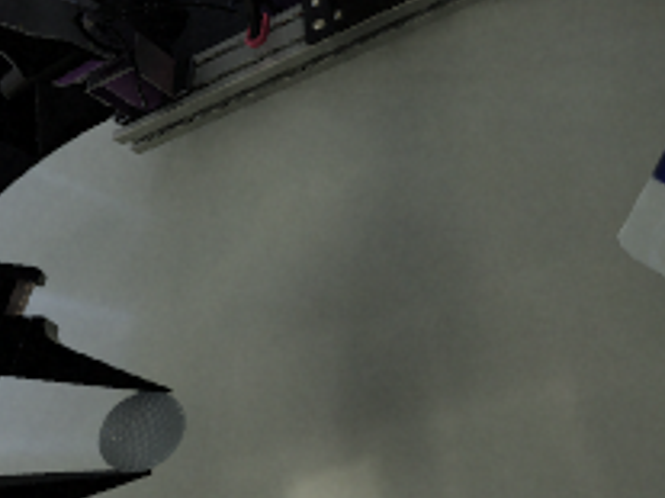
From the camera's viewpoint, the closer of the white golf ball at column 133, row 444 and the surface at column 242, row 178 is the white golf ball at column 133, row 444.
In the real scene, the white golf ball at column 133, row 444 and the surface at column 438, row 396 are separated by 19 cm, point to point.
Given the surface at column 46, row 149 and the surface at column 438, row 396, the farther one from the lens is the surface at column 46, row 149.
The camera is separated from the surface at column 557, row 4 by 43 cm.
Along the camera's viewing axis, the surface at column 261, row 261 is 53 cm out.
